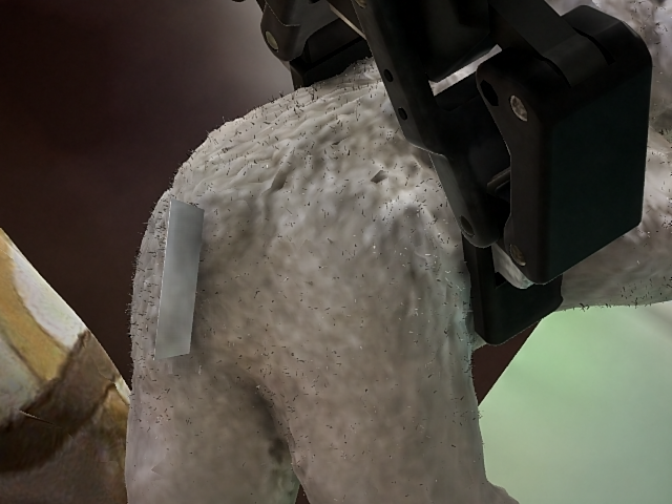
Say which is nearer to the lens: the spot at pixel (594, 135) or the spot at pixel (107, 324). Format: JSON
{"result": "spot at pixel (594, 135)"}
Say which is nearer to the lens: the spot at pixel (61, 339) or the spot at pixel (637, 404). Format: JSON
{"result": "spot at pixel (637, 404)"}
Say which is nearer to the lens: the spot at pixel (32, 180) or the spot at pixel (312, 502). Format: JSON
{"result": "spot at pixel (312, 502)"}
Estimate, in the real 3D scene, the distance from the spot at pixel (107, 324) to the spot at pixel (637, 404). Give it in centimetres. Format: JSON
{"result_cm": 31.4}
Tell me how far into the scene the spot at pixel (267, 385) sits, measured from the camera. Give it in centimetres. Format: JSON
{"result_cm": 56.3}
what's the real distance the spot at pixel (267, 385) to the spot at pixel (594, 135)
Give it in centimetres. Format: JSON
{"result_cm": 10.5}
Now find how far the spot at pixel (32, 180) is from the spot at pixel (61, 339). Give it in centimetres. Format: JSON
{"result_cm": 14.8}
